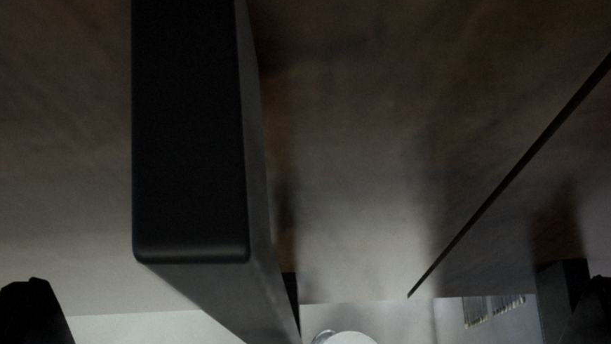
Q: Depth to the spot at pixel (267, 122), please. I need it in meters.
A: 0.108m
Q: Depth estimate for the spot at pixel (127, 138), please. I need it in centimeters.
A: 11.2cm
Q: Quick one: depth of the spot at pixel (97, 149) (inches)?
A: 4.6in
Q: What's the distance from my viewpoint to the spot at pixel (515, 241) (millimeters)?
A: 202mm
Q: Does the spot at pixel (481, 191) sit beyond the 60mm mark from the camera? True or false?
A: true
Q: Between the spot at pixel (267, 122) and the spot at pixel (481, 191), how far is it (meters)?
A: 0.066m
